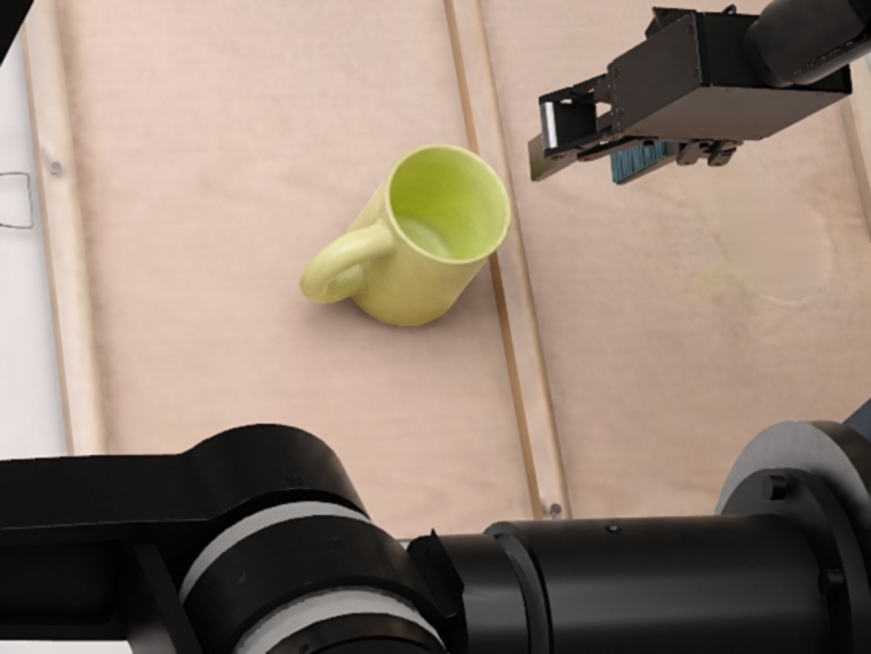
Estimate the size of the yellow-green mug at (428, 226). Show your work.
Real size ≈ 11.7 cm
Edge pixels: (360, 306), (485, 161)
Apparent size = sqrt((485 - 360)^2 + (306 - 161)^2) = 191 px
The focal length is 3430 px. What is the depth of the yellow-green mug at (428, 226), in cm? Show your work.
Distance from the camera = focal length * real size / apparent size = 3430 * 11.7 / 191 = 210.1 cm
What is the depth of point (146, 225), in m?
2.03
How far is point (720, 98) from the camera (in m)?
1.78
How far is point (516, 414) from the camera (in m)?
2.06
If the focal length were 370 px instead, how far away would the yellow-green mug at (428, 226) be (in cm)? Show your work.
Distance from the camera = focal length * real size / apparent size = 370 * 11.7 / 191 = 22.7 cm
